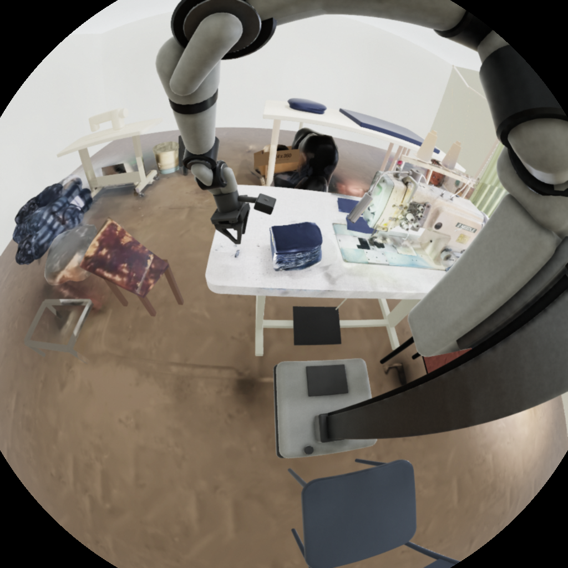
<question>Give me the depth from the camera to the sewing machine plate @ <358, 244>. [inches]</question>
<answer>28.0</answer>
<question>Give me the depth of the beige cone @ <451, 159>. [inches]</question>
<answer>26.6</answer>
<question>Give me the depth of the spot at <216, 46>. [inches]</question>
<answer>3.8</answer>
